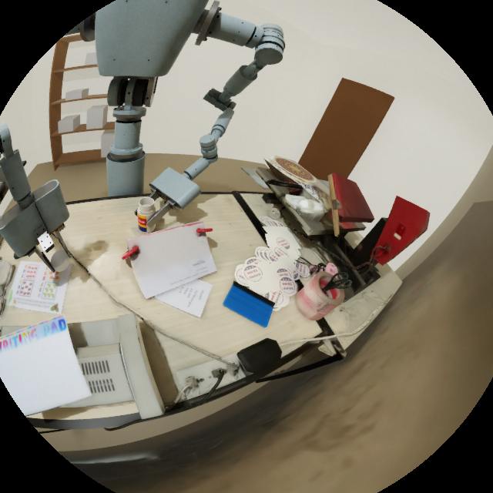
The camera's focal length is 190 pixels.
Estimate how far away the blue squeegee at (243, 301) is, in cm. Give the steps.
Real span ≈ 13.0 cm
Endpoints: (228, 293), (270, 316)
Span in pixels = √((270 - 228)² + (316 - 293)²) = 48 px
Depth = focal length · real span / span in pixels = 190 · 13.0 / 48 = 51.5 cm
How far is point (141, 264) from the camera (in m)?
0.418
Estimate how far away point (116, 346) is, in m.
0.237
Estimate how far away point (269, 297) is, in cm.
53.7
